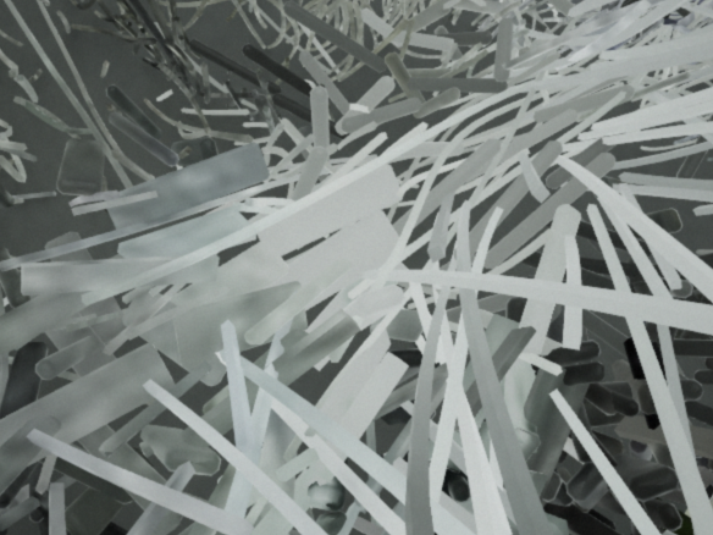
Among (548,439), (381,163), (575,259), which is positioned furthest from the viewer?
(381,163)

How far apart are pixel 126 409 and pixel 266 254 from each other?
0.06m

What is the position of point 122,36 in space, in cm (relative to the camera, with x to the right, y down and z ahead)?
(-11.0, -10.9, 30.2)

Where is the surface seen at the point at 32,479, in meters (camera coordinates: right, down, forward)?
(-0.104, 0.068, 0.203)

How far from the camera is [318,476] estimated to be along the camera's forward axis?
0.461 ft

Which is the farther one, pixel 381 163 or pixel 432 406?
pixel 381 163

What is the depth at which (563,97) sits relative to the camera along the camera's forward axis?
0.27 metres

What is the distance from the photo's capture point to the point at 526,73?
237 millimetres

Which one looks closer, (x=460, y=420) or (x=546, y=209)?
(x=460, y=420)

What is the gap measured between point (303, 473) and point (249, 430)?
0.03m

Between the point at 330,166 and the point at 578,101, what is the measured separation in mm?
104

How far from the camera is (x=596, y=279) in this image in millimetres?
192

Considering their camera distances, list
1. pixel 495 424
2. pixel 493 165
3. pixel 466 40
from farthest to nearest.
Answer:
pixel 466 40 > pixel 493 165 > pixel 495 424

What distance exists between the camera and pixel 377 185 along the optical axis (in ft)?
0.67

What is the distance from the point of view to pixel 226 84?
0.859 feet

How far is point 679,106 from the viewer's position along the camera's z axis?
191mm

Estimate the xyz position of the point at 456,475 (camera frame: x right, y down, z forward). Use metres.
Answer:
(0.023, 0.047, 0.147)

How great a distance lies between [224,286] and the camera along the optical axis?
201 millimetres

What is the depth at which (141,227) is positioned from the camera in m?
0.19

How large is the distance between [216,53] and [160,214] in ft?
0.51

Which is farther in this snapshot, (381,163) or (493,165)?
(493,165)

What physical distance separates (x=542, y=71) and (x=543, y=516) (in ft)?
0.69

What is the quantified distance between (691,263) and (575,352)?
0.07m
